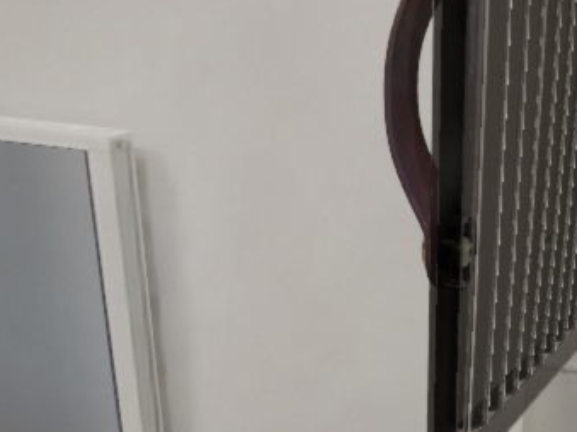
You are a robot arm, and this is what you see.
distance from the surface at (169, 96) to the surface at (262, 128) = 107 mm.
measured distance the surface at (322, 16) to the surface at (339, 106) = 79 mm.
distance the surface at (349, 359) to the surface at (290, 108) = 255 mm.
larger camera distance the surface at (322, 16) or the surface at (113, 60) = The surface at (113, 60).
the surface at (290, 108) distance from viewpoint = 795 mm.
